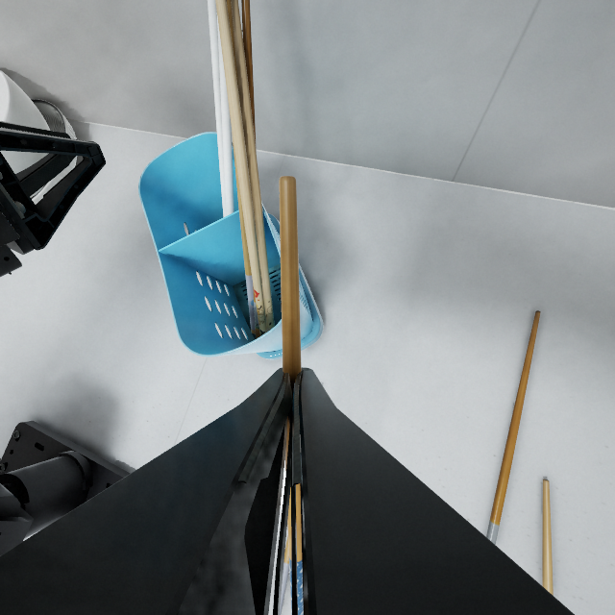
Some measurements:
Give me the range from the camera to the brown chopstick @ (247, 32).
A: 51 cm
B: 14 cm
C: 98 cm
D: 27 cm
B: 14 cm

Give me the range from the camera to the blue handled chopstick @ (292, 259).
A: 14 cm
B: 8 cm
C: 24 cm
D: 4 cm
B: 8 cm

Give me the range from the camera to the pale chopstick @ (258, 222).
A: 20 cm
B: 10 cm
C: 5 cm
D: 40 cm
A: 20 cm

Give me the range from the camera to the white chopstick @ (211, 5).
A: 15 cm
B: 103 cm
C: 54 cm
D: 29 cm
A: 15 cm

